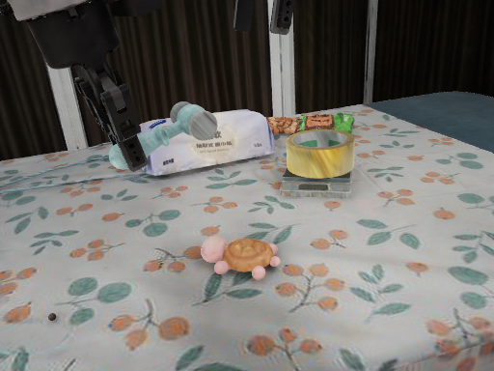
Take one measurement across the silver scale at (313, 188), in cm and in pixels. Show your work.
Physical size ≈ 9.8 cm
Edge pixels: (282, 181), (352, 184)
Apparent size = √((352 − 282)² + (184 − 181)²) = 70 px
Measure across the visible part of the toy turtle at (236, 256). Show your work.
Physical size ≈ 8.5 cm
Edge pixels: (200, 251), (279, 262)
Apparent size = √((279 − 200)² + (262 − 251)²) = 80 px
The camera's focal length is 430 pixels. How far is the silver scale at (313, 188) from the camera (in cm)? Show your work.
Distance from the camera = focal length × physical size ÷ apparent size = 430 × 9.8 ÷ 70 = 60.2 cm
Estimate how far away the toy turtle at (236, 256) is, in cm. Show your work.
Distance from the camera = focal length × physical size ÷ apparent size = 430 × 8.5 ÷ 80 = 45.7 cm
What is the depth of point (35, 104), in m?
1.00
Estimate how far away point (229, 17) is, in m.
1.05
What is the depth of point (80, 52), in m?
0.40
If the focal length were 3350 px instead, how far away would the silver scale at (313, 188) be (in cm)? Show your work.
Distance from the camera = focal length × physical size ÷ apparent size = 3350 × 9.8 ÷ 70 = 469.0 cm
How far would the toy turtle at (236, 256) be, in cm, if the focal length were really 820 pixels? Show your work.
Distance from the camera = focal length × physical size ÷ apparent size = 820 × 8.5 ÷ 80 = 87.1 cm
